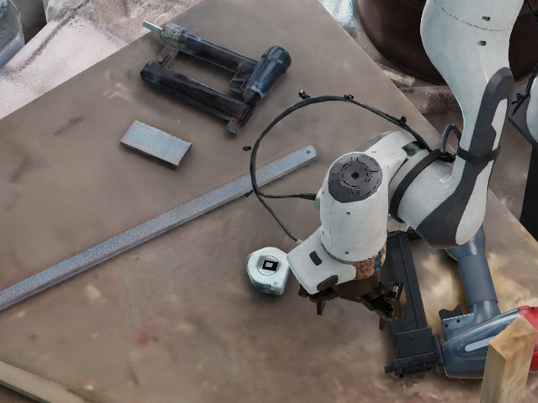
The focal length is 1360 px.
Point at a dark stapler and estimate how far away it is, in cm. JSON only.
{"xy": [239, 114], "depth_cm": 223.2}
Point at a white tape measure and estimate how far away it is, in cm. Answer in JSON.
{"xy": [261, 272], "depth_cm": 208.4}
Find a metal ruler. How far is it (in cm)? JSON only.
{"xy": [224, 192], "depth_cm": 218.4}
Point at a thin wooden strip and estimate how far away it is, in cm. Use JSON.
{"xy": [42, 395], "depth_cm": 198.6}
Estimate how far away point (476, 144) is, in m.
1.669
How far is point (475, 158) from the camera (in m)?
1.674
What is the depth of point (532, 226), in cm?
260.0
